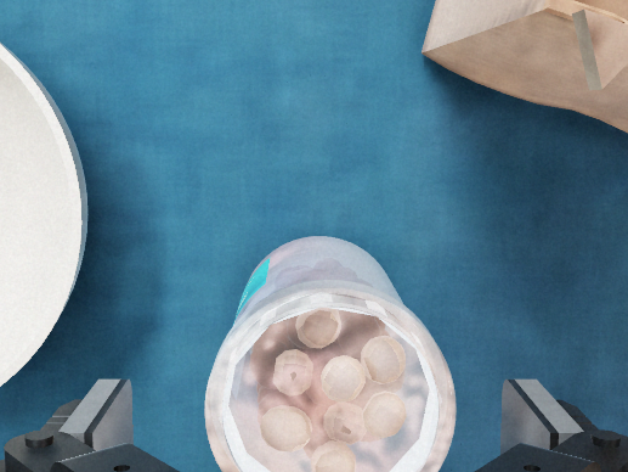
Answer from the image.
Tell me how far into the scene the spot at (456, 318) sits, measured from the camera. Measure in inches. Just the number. 11.6
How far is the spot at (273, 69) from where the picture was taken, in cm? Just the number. 28.2
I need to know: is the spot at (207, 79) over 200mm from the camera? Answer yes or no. Yes.
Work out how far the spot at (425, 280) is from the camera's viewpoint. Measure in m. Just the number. 0.293
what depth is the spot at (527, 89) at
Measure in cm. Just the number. 25.5
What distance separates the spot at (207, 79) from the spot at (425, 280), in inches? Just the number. 3.9
